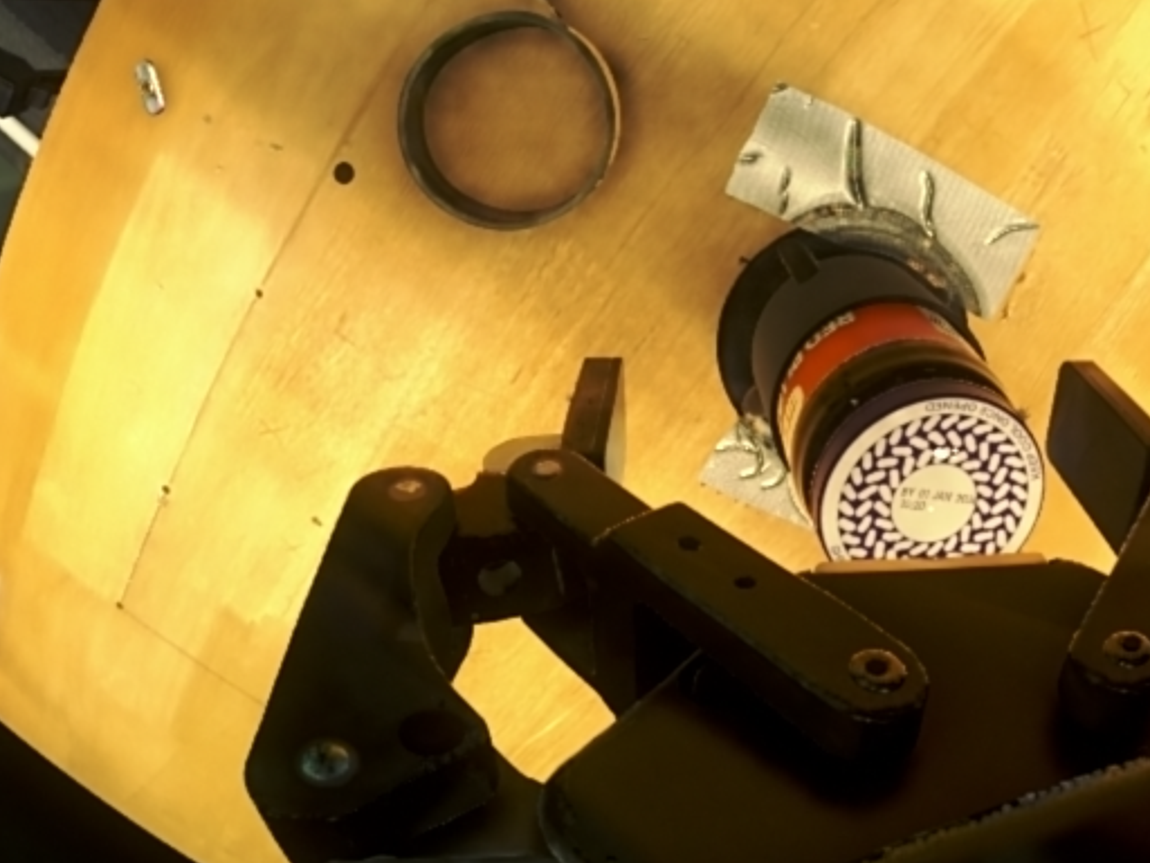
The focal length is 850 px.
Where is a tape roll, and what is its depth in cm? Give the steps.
Pixel: (409, 129)
Edges: (508, 11), (508, 230)
Size in pixels = 230 − 11 = 219 px
Actual size ≈ 8.1 cm
Depth = focal length × actual size ÷ size in pixels = 850 × 8.1 ÷ 219 = 31.4 cm
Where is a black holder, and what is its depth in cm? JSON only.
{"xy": [818, 270], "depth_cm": 31.4}
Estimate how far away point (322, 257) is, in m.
0.341
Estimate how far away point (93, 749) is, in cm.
44.6
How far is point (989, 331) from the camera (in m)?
0.341
